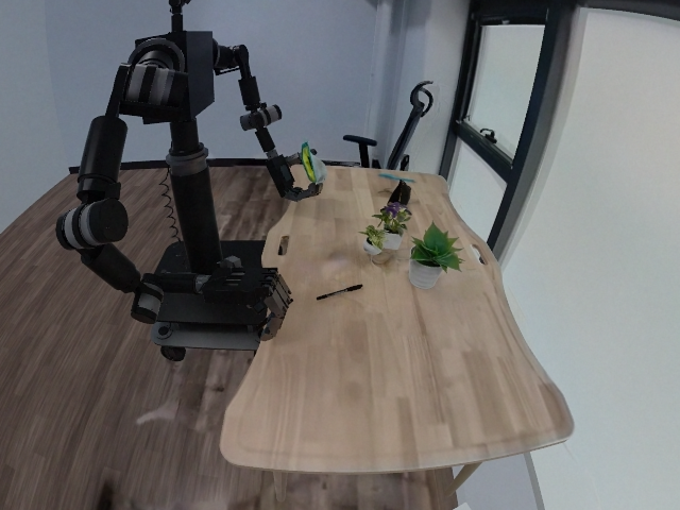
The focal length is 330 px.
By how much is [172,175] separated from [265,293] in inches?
27.70

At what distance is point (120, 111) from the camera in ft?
1.699

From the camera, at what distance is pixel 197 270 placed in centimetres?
130.9

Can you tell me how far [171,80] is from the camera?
54.1 centimetres

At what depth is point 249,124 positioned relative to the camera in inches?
48.57

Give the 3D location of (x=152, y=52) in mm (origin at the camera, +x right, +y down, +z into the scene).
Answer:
(-476, -514, 623)

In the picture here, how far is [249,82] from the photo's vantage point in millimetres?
1253

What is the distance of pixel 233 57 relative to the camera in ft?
3.850

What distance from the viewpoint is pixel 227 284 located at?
0.683 meters

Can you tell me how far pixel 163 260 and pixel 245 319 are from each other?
609mm

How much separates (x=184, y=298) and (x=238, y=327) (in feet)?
0.932

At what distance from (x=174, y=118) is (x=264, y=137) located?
0.577 metres

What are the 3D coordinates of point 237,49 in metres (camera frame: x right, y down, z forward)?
(-0.438, -0.879, 1.160)

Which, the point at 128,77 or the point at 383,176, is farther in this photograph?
the point at 383,176

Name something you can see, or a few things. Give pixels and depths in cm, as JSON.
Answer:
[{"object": "green leafy plant", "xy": [425, 255], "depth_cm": 89.3}, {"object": "light blue pouch", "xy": [316, 174], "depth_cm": 113.4}, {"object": "small pale green plant", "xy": [374, 247], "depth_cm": 102.4}]

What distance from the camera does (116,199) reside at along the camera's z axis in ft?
1.489

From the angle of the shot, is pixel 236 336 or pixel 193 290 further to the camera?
pixel 236 336

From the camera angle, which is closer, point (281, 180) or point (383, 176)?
point (281, 180)
